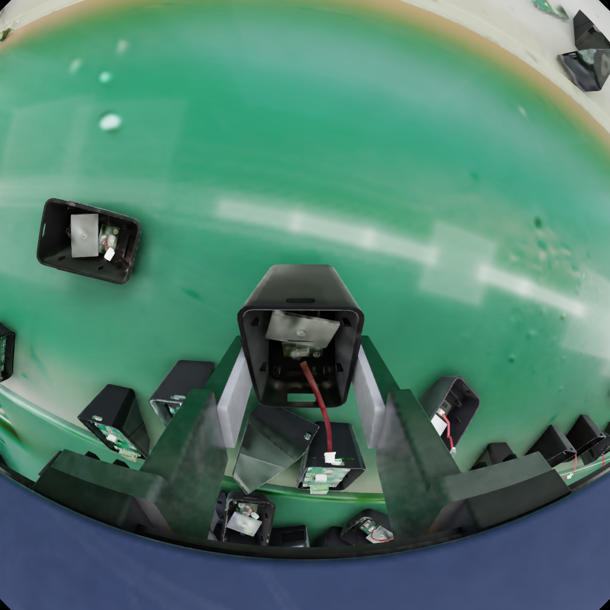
- which one is more distant pixel 230,107 or the black housing at 308,309
- Pixel 230,107.
- which one is more distant pixel 352,237 or pixel 314,532
- Pixel 314,532.
- which one is more distant pixel 367,356 or pixel 332,84
- Pixel 332,84.
- which one is more distant pixel 223,210 or pixel 116,382
- Pixel 116,382.
- Distance from the black housing at 308,309 to pixel 332,84?
- 141mm.
